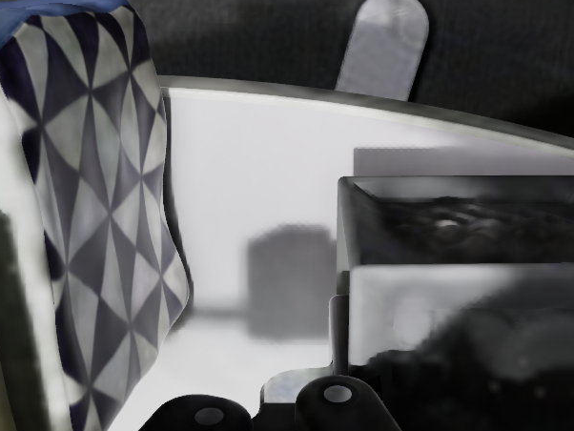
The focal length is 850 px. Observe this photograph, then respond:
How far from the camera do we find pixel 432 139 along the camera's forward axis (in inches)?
8.40

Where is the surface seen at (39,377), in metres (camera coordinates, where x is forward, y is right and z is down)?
(0.150, -0.044, 0.029)

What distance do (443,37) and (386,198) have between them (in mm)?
793

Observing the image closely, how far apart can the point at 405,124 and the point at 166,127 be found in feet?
0.196

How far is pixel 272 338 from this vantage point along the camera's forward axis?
0.233 metres

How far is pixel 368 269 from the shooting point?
0.416 feet

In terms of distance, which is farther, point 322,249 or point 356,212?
point 322,249

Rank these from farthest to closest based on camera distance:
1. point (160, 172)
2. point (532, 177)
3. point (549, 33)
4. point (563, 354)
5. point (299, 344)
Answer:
point (549, 33)
point (299, 344)
point (160, 172)
point (532, 177)
point (563, 354)

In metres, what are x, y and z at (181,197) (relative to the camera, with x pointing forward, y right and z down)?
(0.222, -0.028, -0.005)

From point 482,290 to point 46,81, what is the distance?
8.1cm

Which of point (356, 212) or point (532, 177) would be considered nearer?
point (356, 212)

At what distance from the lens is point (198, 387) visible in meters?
0.239

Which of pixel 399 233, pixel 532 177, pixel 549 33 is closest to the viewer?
pixel 399 233

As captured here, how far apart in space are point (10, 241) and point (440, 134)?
4.46 inches

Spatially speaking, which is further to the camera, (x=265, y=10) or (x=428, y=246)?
(x=265, y=10)

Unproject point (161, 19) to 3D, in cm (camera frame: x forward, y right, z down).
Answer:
(94.2, -13.9, -21.7)

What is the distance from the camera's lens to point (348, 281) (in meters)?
0.179

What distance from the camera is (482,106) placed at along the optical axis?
946 millimetres

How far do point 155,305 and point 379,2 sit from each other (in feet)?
2.488

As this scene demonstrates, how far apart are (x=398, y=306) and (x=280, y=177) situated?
0.093m

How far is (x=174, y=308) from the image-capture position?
21.3 centimetres

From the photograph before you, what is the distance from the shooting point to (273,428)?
12.5 cm

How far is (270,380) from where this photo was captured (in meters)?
0.138
